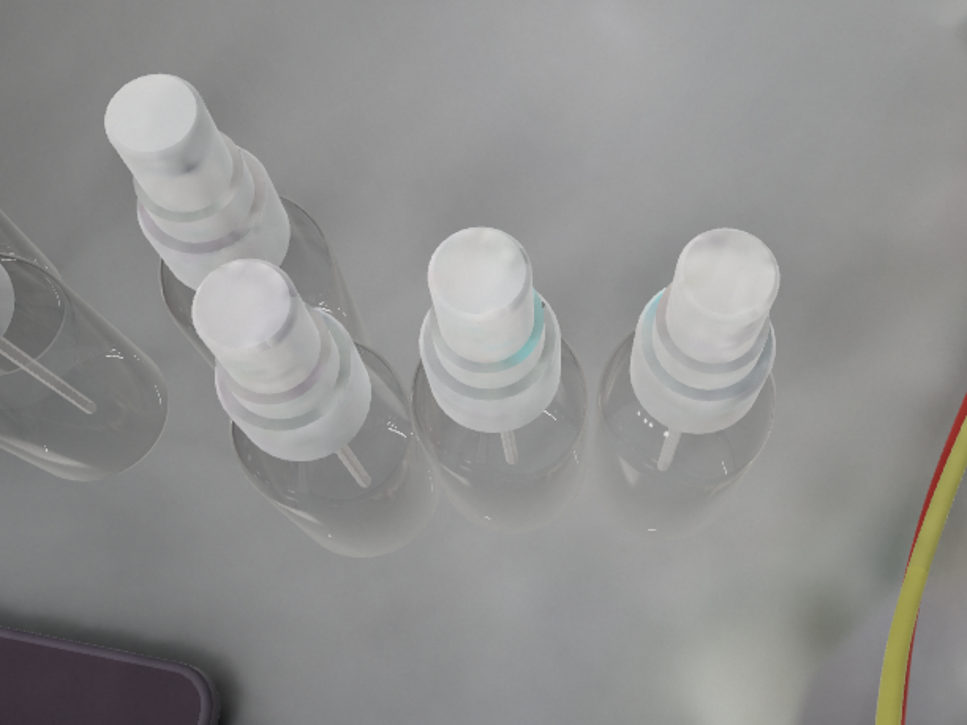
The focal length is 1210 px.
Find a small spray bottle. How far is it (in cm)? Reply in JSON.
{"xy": [681, 387], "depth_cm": 17.7}
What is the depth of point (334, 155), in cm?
27.9
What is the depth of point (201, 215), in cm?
17.8
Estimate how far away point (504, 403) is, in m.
0.177
